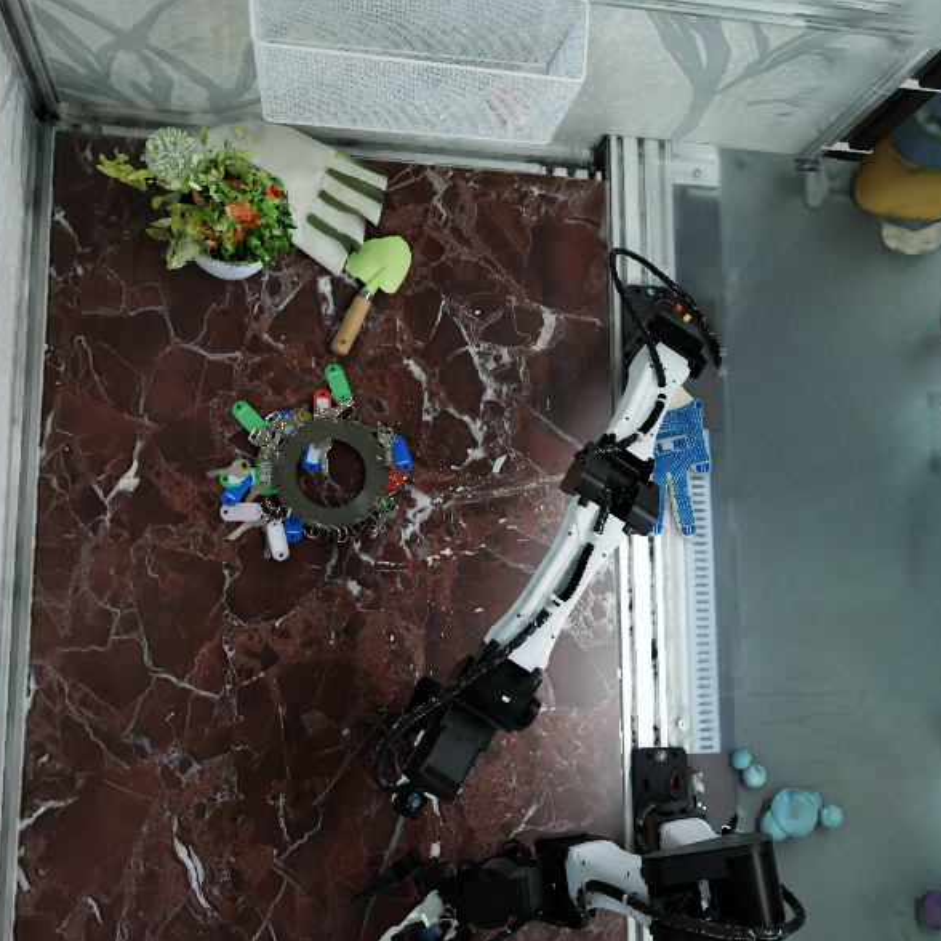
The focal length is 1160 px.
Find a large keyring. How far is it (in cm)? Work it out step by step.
Location: (316, 447)
Opposite edges: (221, 500), (396, 435)
Size in pixels = √((396 - 221)² + (500 - 435)²) = 187 px
Real size ≈ 22.6 cm
Depth = focal length · real size / size in pixels = 1160 · 22.6 / 187 = 140.2 cm
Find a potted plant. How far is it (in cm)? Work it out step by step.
Location: (213, 228)
Opposite edges: (159, 129), (257, 270)
Size in pixels = √((257 - 159)² + (270 - 129)²) = 172 px
Real size ≈ 18.7 cm
Depth = focal length · real size / size in pixels = 1160 · 18.7 / 172 = 126.1 cm
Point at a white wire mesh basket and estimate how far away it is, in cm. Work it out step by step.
Location: (559, 112)
Opposite edges: (250, 34), (585, 62)
Size in pixels = √((585 - 250)² + (62 - 34)²) = 336 px
Real size ≈ 36.0 cm
Depth = focal length · real size / size in pixels = 1160 · 36.0 / 336 = 124.3 cm
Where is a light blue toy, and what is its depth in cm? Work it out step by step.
Location: (799, 812)
Opposite edges: (760, 818), (835, 805)
Size in pixels = √((835 - 760)² + (818 - 805)²) = 76 px
Real size ≈ 10.0 cm
Depth = focal length · real size / size in pixels = 1160 · 10.0 / 76 = 152.6 cm
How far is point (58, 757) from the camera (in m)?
1.309
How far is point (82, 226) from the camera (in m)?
1.408
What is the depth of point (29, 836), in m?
1.289
